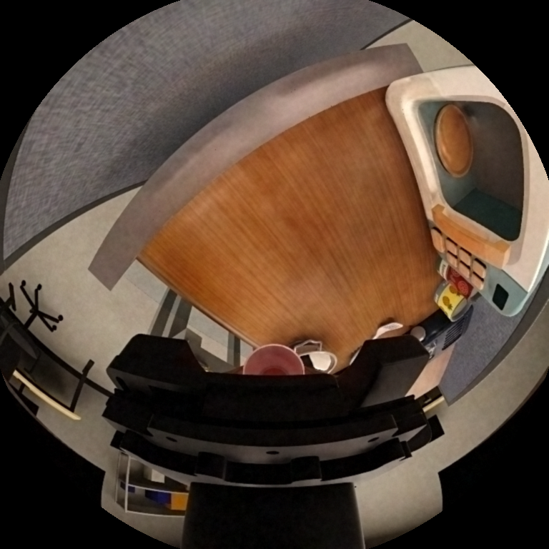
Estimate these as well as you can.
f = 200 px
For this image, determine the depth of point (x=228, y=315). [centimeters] 23.7 centimeters.
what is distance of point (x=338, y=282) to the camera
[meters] 0.227 meters.
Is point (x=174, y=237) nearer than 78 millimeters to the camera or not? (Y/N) N.
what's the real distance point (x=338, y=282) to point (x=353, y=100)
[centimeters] 19.5 centimeters.
